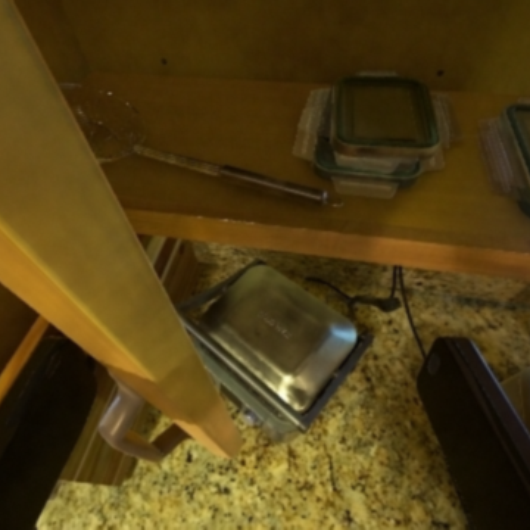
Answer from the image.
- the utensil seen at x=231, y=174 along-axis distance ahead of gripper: 0.291 metres
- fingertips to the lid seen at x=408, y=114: 0.387 metres
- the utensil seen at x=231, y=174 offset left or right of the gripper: 0.030 metres to the left
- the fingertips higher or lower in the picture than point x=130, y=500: Higher
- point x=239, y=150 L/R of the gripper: Left
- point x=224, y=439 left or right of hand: Left
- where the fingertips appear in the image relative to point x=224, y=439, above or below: Above
